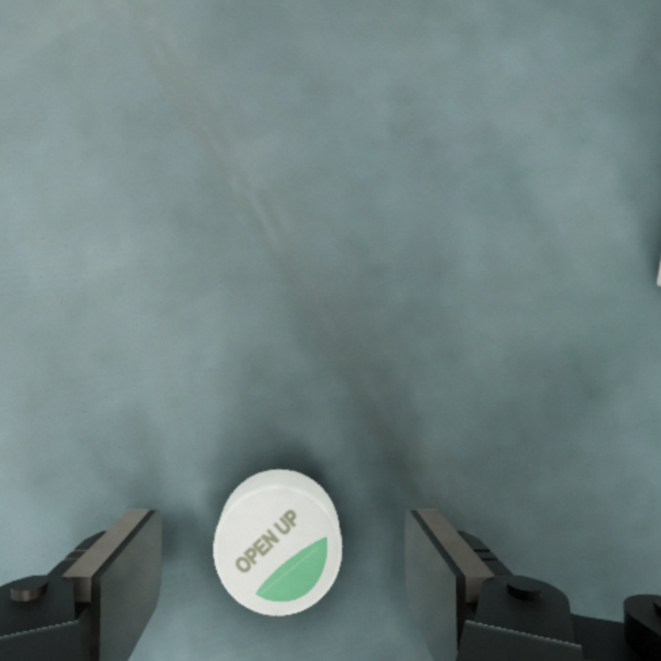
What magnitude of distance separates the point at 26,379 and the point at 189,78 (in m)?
0.092

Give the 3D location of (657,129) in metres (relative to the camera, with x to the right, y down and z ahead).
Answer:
(0.088, -0.055, 0.145)

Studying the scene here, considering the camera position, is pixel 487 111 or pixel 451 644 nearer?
pixel 451 644

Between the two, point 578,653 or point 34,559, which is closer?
point 578,653

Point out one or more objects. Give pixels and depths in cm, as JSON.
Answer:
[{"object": "small white cylinder", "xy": [265, 515], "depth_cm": 12.1}]

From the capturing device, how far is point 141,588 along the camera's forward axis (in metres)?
0.105

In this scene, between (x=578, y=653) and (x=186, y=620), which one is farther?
(x=186, y=620)

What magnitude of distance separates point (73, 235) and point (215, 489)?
7.8 centimetres

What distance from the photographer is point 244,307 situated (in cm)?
13.6

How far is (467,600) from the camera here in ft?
0.287

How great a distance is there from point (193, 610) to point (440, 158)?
13.6 cm

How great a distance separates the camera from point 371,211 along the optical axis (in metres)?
0.139

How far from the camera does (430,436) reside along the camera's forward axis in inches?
5.46

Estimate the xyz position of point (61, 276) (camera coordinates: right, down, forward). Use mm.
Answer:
(-72, -15, 132)

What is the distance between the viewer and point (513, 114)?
0.466 ft

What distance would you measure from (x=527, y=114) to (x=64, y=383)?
0.473ft

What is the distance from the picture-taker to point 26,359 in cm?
13.1

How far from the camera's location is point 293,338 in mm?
136
